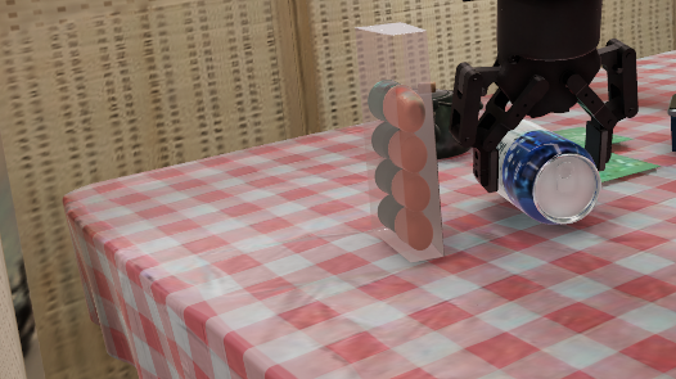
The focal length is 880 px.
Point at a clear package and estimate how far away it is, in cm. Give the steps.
Location: (406, 165)
Endpoints: (390, 23), (410, 262)
Span in the image = √((410 − 390)² + (262 − 23)²) = 240 px
True span ≈ 17.1 cm
Depth = focal length × true span / span in the image = 880 × 17.1 / 240 = 62.7 cm
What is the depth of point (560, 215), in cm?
66.6
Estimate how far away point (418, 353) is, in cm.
50.2
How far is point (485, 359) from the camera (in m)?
0.489
